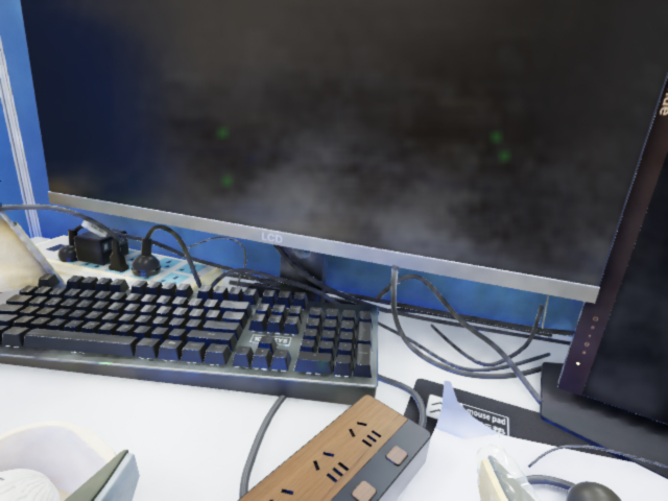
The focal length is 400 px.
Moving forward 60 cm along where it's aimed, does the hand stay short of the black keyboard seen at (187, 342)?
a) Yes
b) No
b)
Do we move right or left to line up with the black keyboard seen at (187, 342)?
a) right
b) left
b)
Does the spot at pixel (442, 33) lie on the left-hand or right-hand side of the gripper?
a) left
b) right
b)
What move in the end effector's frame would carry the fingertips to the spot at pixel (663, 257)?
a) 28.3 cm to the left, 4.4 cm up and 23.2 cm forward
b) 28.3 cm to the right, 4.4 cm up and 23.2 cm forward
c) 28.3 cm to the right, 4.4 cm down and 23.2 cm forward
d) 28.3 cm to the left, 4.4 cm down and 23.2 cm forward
c)
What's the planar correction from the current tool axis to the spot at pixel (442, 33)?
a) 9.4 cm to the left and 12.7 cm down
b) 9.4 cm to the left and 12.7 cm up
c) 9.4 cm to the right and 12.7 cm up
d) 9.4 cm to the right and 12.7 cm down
c)
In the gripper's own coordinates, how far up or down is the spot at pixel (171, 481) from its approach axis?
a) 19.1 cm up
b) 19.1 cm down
b)
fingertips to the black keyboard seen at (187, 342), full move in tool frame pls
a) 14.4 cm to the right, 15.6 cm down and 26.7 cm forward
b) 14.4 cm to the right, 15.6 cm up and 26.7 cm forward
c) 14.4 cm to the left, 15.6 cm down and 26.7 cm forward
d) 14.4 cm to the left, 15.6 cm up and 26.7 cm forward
c)
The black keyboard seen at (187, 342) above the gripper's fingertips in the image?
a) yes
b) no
a)
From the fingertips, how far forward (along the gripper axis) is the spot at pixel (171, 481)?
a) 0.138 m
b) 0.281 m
a)
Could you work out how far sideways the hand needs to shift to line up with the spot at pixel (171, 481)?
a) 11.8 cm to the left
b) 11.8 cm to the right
a)
